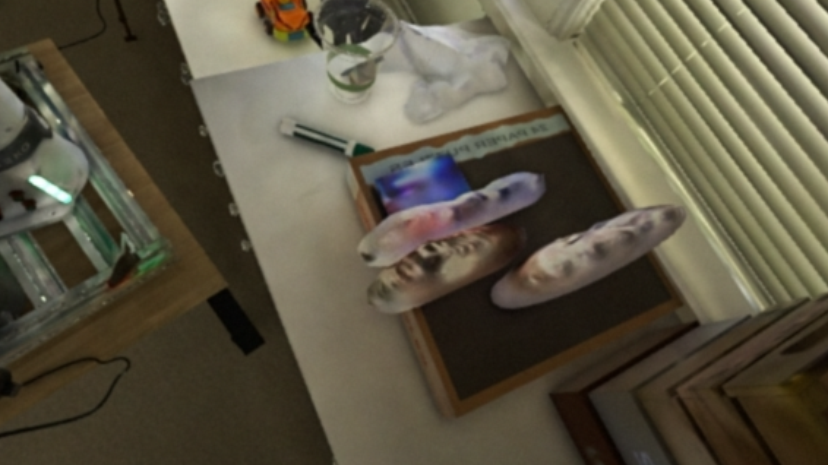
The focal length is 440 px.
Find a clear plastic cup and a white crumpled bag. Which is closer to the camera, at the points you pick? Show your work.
Clear plastic cup: pixel (348, 29), depth ≈ 53.7 cm
White crumpled bag: pixel (468, 73), depth ≈ 60.9 cm
Comparison: 53.7 < 60.9
Closer: clear plastic cup
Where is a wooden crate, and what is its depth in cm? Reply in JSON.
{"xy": [748, 429], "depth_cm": 28.7}
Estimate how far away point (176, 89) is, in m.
1.738
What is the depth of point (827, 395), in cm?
25.4
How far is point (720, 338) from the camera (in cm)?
40.7
